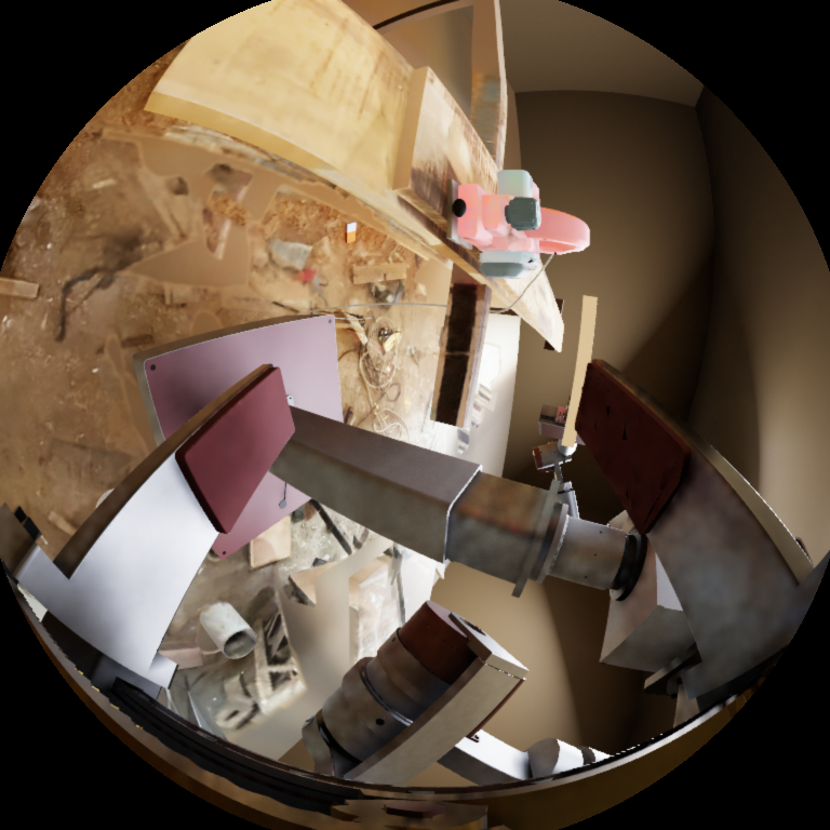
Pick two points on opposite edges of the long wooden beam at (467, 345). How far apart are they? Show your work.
True size ≈ 8.0 cm
Edges: (440, 342), (482, 348)
Size in pixels = √((482 - 440)² + (348 - 342)²) = 42 px
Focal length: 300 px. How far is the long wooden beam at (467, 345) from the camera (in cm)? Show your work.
Distance = focal length × true size / size in pixels = 300 × 8.0 / 42 = 57.1 cm
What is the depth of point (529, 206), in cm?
25.3
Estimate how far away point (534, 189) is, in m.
0.334
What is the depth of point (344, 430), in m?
0.638
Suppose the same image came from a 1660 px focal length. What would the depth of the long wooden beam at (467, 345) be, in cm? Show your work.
Distance = focal length × true size / size in pixels = 1660 × 8.0 / 42 = 316.2 cm
